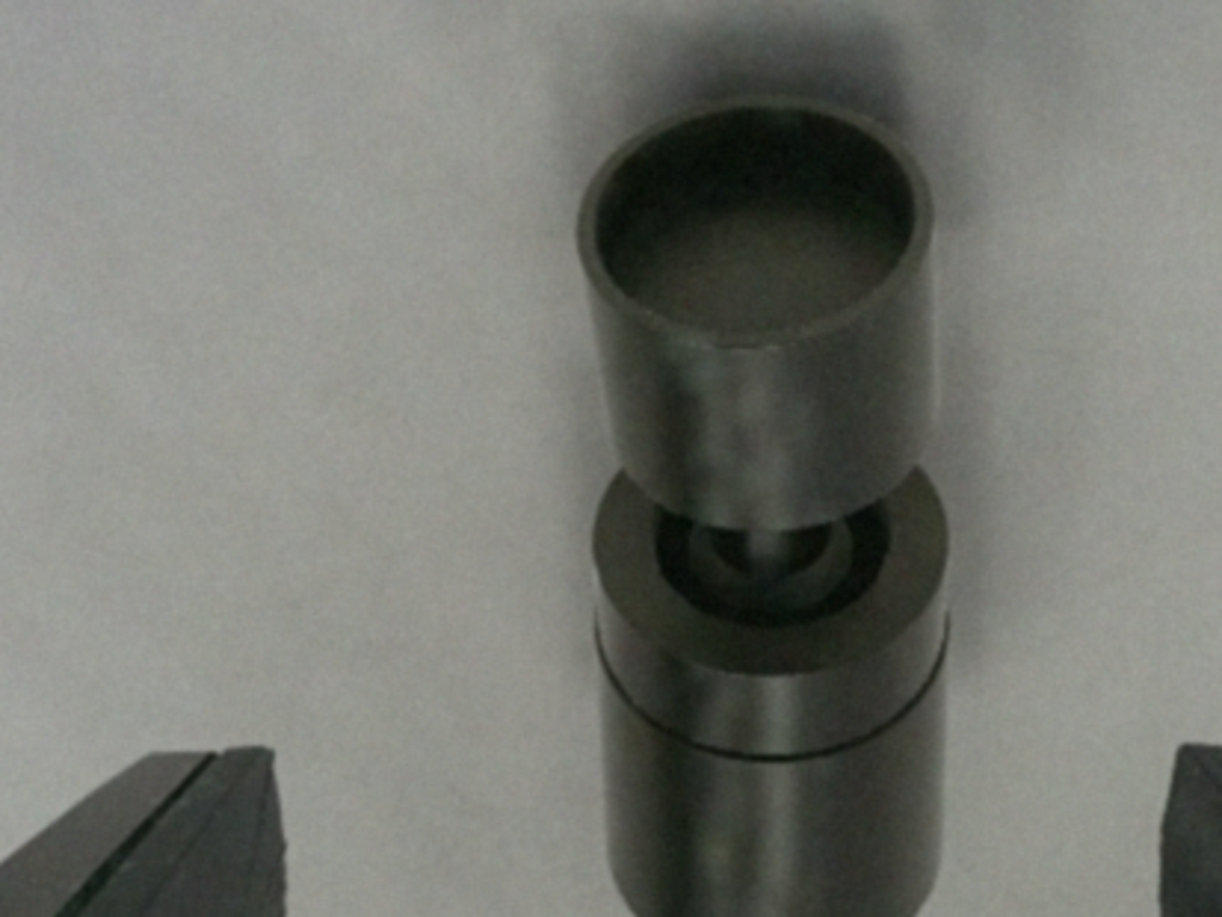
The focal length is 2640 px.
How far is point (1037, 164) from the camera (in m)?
0.188
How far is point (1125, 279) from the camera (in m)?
0.196
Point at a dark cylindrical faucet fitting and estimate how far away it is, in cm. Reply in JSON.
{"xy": [687, 255], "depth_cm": 17.9}
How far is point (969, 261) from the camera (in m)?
0.195
